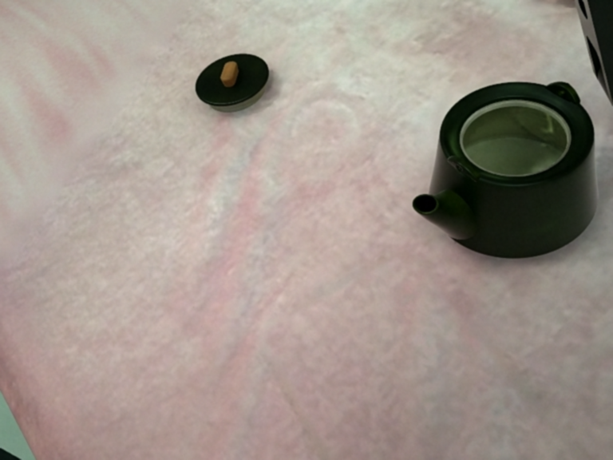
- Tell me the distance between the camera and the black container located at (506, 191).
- 0.321 meters.
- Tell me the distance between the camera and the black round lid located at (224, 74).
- 0.478 meters.
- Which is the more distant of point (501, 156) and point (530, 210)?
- Point (501, 156).
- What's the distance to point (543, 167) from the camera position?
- 0.386 meters.
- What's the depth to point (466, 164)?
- 0.325 meters.
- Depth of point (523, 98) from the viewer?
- 0.358 meters.
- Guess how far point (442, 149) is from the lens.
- 0.343 meters.
